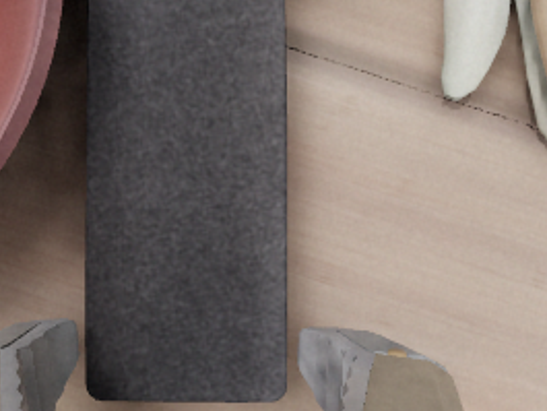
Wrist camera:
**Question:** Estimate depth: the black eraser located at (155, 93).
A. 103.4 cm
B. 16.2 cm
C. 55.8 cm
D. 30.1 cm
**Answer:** B.

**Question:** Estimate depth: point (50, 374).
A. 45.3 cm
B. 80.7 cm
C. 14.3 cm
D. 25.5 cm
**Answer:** C.

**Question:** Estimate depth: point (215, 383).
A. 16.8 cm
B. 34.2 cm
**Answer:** A.

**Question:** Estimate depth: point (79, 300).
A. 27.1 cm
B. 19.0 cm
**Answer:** B.

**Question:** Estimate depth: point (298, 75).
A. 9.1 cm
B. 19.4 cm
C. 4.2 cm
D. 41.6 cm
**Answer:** B.

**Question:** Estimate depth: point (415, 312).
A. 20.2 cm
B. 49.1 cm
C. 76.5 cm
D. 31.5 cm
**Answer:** A.

